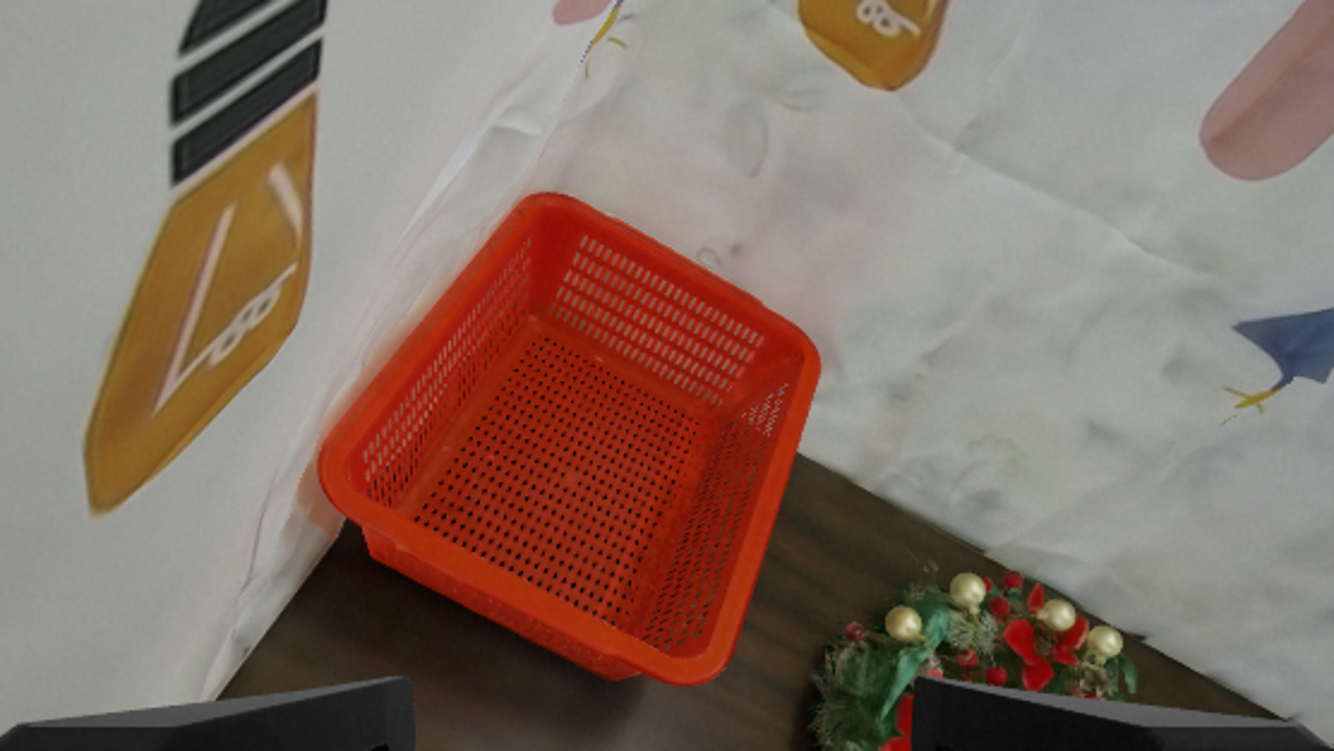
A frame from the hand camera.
Along the camera's viewing axis, the green ribbon at pixel (908, 668) is 0.645 m out.
Side to side, the width of the red plastic basket at pixel (620, 653) is about 0.258 m.
